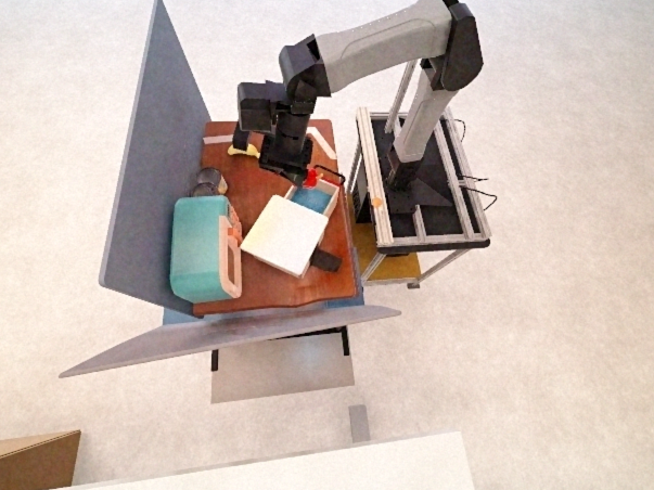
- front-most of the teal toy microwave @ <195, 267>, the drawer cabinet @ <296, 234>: the teal toy microwave
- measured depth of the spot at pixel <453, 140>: 90.3 cm
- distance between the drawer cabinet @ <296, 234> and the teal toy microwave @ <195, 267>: 21.8 cm
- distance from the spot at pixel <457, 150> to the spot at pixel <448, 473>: 83.9 cm
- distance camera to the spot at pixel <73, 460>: 103.1 cm
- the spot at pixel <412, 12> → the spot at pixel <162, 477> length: 84.1 cm
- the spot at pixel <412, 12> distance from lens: 37.8 cm
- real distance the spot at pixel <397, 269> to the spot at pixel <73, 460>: 144.2 cm
